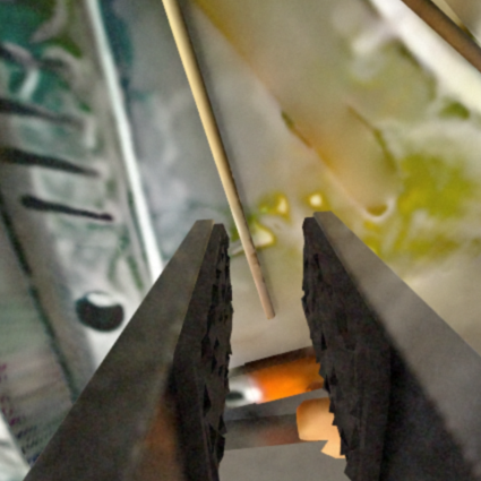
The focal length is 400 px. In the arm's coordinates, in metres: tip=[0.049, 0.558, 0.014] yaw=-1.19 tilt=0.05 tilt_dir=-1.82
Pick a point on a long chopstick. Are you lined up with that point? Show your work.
Long chopstick: pixel (415, 1)
Going straight down, the gripper lands at: (249, 184)
Offset right in the image ≈ 0.063 m
Offset up in the image ≈ 0.060 m
Image right, in the arm's axes = (cos(yaw), sin(yaw)) = (cos(-1.19), sin(-1.19)) = (0.372, -0.928)
Image up, in the arm's axes = (-sin(yaw), cos(yaw)) = (0.928, 0.372)
Move = offset right * image right + offset up * image up = 0.063 * (0.372, -0.928) + 0.060 * (0.928, 0.372) = (0.079, -0.036) m
Target = tip + move = (0.049, 0.558) + (0.079, -0.036) = (0.128, 0.522) m
Length of the move = sqrt(0.079^2 + (-0.036)^2) = 0.087 m
Lined up (within 0.02 m)? 0.087 >= 0.02, so no
